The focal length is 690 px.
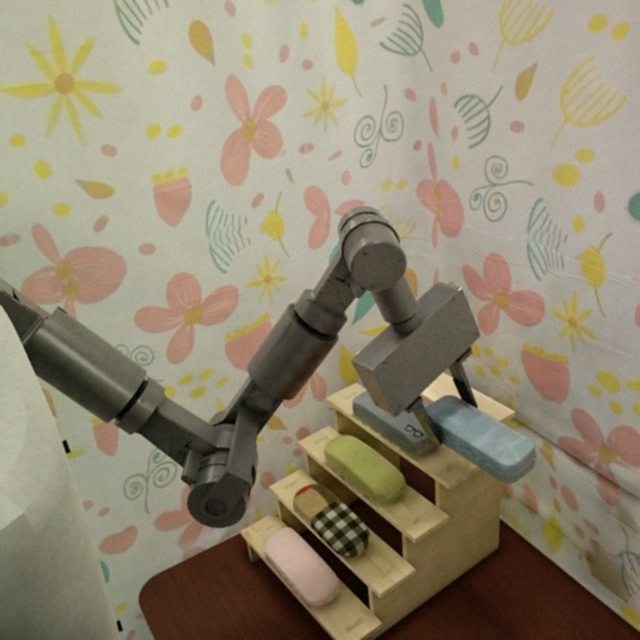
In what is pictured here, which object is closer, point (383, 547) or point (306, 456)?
point (383, 547)

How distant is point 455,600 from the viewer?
109.0 cm

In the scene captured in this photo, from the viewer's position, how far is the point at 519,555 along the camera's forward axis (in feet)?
3.79

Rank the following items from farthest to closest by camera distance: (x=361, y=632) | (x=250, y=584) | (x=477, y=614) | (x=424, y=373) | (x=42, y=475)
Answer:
(x=250, y=584)
(x=477, y=614)
(x=361, y=632)
(x=424, y=373)
(x=42, y=475)

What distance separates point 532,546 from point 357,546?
1.124 ft

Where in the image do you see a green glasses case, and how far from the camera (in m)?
(346,451), 1.107 m

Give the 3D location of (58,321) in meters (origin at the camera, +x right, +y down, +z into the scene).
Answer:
(-0.277, 0.001, 0.734)

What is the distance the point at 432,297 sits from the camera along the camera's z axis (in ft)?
2.92

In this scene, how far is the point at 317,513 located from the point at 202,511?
1.166 feet

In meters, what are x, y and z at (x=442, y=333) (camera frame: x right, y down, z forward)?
(0.155, 0.017, 0.879)

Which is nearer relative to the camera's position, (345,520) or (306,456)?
(345,520)

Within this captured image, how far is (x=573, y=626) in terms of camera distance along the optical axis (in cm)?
103.0

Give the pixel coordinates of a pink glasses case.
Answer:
(312, 575)

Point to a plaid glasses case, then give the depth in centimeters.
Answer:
(318, 517), 107.4 centimeters

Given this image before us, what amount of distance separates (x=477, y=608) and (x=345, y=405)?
1.239 feet

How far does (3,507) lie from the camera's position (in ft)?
0.90

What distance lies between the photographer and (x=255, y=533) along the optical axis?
118.4cm

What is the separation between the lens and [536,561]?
1.14 meters

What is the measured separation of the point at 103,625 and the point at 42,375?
44.8cm

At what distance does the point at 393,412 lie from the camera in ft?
2.84
